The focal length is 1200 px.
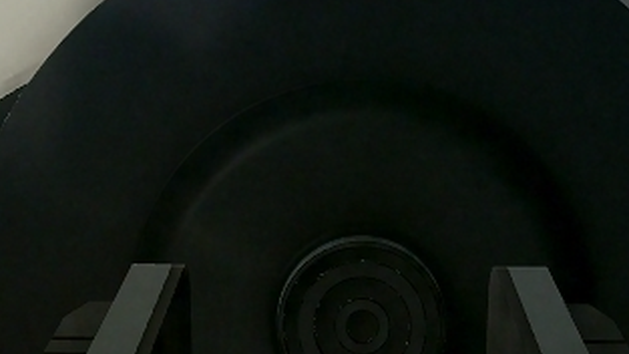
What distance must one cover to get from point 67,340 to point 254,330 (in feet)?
0.23

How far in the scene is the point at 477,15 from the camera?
0.22 metres

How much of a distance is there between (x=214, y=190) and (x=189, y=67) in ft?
0.08

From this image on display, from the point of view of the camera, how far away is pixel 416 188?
208 mm

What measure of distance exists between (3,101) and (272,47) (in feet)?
0.18

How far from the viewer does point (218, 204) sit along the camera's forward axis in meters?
0.21

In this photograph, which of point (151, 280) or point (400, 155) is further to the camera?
point (400, 155)

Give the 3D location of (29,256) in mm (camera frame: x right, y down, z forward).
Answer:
(-51, 14, 218)

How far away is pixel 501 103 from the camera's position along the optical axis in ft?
0.71

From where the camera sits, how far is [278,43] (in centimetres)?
21.8

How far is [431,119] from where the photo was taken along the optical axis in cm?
21.0

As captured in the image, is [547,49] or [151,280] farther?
[547,49]

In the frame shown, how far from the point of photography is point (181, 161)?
21.7cm

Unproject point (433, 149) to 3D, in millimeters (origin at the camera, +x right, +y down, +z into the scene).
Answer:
(21, -5, 208)

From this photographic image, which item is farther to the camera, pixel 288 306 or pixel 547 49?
pixel 547 49

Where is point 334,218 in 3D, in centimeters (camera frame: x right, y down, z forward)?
(0.3, 0.7, 20.8)

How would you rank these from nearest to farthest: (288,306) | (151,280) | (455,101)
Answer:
(151,280)
(288,306)
(455,101)

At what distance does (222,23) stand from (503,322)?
0.10 metres

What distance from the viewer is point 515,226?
20.7cm

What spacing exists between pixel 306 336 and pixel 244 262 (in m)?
0.02

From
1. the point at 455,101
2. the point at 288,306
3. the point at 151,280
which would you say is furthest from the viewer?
the point at 455,101

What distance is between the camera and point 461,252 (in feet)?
0.68

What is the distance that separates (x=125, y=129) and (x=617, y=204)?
0.09m
